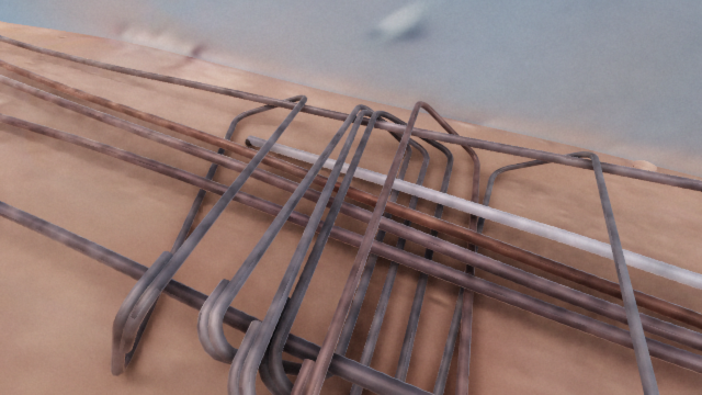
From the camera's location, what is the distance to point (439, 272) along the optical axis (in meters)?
0.196

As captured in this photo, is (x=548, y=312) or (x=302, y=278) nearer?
(x=302, y=278)

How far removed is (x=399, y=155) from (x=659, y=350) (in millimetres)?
166

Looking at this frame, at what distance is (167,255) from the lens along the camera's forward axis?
151 millimetres

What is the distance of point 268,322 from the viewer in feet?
0.429

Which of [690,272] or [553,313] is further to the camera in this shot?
[690,272]

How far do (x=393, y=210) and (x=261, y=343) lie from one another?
13.5 cm

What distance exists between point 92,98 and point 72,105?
0.030 meters

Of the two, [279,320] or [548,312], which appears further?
[548,312]

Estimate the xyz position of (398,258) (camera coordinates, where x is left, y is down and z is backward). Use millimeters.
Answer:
(-28, 36, -204)

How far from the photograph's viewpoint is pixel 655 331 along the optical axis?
0.564ft

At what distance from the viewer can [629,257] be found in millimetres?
207

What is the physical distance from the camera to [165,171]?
0.252 m

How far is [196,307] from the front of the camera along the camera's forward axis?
0.505 feet

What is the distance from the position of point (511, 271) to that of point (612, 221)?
60mm

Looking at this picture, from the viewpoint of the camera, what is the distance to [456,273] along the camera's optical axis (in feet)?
0.638

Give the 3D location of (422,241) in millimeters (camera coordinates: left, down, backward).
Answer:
(-44, 27, -208)
